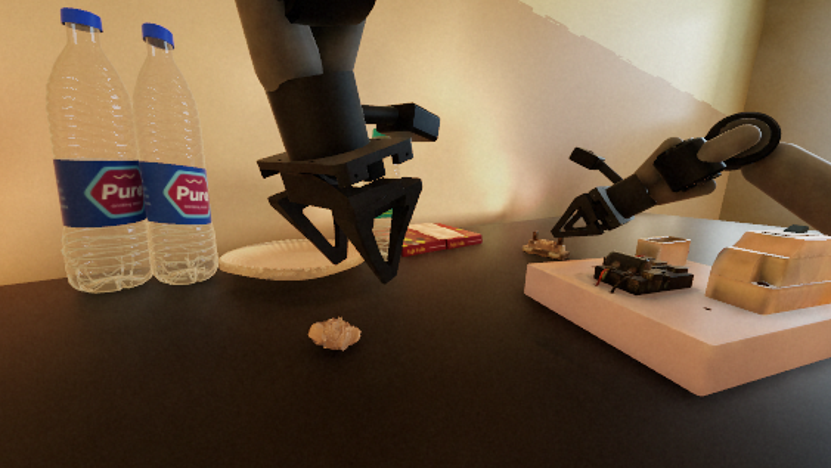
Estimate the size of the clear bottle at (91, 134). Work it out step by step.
Physical size ≈ 28.4 cm
Edge pixels: (79, 23), (110, 292)
Size in the image = √((110 − 79)² + (292 − 23)²) = 271 px
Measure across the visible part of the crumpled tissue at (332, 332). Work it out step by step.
Physical size ≈ 3.7 cm
Edge pixels: (314, 323), (354, 343)
Size in the image = √((354 − 314)² + (343 − 323)²) = 45 px
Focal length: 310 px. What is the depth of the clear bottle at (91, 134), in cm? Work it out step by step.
Distance from the camera = focal length × physical size ÷ size in the image = 310 × 28.4 ÷ 271 = 32.5 cm
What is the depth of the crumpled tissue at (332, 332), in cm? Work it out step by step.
Distance from the camera = focal length × physical size ÷ size in the image = 310 × 3.7 ÷ 45 = 25.5 cm
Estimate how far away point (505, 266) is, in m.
0.500
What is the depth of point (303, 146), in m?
0.187
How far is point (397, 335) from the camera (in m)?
0.280
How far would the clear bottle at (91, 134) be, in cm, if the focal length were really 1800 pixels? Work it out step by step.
Distance from the camera = focal length × physical size ÷ size in the image = 1800 × 28.4 ÷ 271 = 188.6 cm
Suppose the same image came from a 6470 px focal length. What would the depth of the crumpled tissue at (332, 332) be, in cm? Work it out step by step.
Distance from the camera = focal length × physical size ÷ size in the image = 6470 × 3.7 ÷ 45 = 532.0 cm
